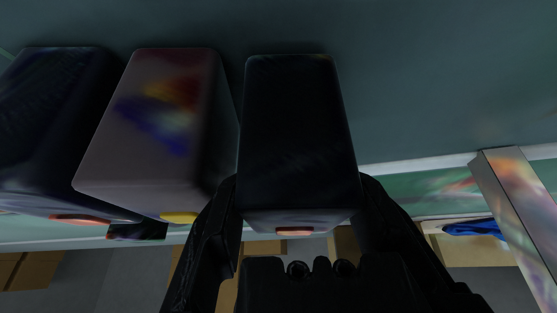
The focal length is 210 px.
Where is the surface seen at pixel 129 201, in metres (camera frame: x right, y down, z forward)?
(-0.077, 0.023, 0.106)

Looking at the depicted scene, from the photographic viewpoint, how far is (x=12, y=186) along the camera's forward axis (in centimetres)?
8.5

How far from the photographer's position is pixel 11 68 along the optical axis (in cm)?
11.6

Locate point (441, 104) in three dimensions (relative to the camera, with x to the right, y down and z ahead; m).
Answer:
(0.145, -0.046, 0.182)

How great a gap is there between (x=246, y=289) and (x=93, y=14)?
0.158 metres

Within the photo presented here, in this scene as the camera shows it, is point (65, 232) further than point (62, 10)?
Yes

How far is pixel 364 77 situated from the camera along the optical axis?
0.506 feet

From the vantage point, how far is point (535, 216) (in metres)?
0.212

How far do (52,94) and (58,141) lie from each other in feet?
0.097

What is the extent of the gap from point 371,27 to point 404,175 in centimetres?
28.2

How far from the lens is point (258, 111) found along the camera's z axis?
102 millimetres

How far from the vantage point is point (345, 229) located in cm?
71.1

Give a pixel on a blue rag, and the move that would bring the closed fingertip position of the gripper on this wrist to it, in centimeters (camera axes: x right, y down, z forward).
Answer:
(475, 229), offset (62.3, 22.6, 53.5)

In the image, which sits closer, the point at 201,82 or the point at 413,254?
the point at 413,254

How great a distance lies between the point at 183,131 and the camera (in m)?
0.098

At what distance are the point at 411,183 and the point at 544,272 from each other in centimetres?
18.6

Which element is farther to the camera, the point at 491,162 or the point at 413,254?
the point at 491,162

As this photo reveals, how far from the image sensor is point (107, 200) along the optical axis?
0.104 meters
